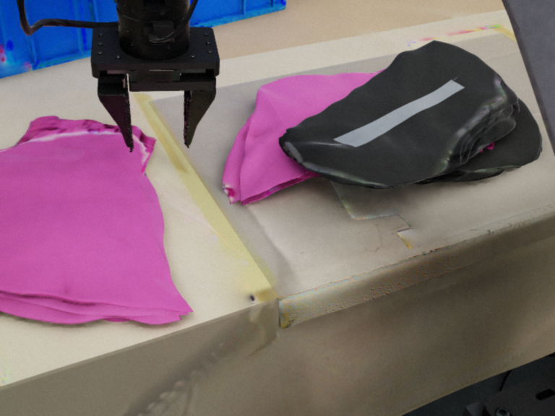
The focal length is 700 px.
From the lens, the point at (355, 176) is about 25.2 inches away.
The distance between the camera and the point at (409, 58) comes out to 31.7 inches.
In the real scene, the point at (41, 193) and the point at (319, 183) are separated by 10.5 inches, point to point.
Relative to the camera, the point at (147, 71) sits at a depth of 22.0 inches.
